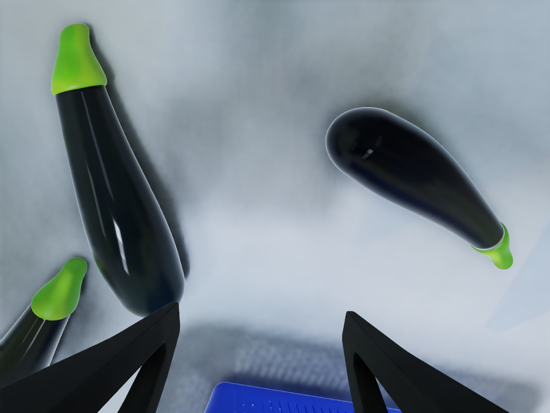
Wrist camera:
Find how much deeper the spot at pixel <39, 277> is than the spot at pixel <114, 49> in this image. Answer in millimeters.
44 millimetres.

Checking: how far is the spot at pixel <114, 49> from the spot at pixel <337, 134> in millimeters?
132 millimetres.

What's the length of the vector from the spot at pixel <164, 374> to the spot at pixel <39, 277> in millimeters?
167 millimetres.

